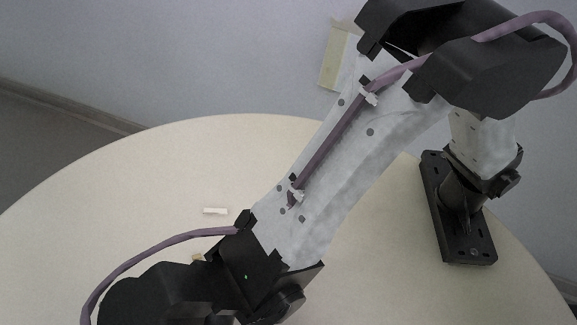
the spot at column 76, row 177 z distance from camera (cm): 59.5
the spot at column 438, row 70 to the spot at column 206, row 262 straight line (cm): 24.5
depth of the spot at column 394, row 186 (cm): 66.5
the spot at column 206, row 262 distance to camera (cm): 36.3
